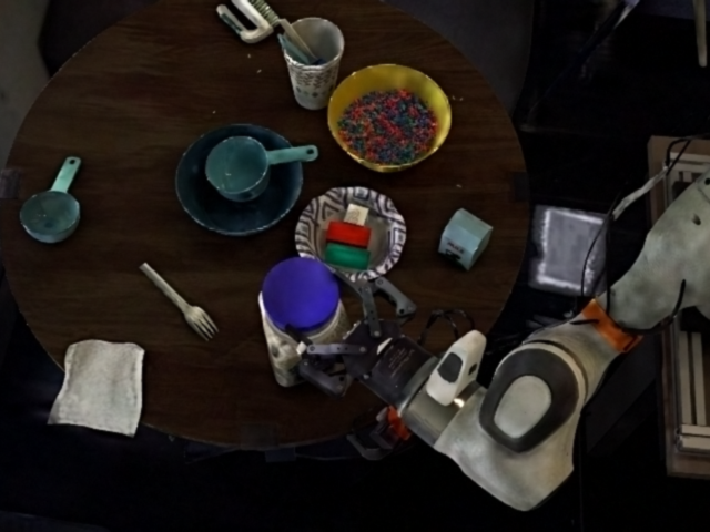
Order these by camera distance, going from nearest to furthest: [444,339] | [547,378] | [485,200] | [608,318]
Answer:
1. [547,378]
2. [608,318]
3. [444,339]
4. [485,200]

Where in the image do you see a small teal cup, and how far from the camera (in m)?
[41,216], 1.394 m

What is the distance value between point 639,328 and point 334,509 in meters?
1.375

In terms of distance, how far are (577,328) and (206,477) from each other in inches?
56.17

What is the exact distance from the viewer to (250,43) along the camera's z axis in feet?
5.045

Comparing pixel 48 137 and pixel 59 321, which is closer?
pixel 59 321

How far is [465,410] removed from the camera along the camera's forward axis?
1.051 metres

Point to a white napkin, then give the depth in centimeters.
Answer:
(109, 378), 129.2 centimeters

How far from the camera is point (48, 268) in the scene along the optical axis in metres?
1.367

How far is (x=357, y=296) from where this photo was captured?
45.52 inches

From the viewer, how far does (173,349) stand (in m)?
1.319

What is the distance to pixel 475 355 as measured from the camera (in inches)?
41.80

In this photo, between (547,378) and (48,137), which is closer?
(547,378)

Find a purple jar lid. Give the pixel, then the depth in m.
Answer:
(287, 290), 1.151 m

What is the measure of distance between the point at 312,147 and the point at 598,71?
1.703 meters

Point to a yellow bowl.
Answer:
(366,85)

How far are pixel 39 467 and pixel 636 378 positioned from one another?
4.557 ft

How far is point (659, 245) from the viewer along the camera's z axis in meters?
0.955

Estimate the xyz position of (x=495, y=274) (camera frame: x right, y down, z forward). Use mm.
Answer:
(197, 12, 1375)

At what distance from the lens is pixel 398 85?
1.461 m

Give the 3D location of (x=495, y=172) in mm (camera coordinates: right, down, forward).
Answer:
(207, -138, 1446)
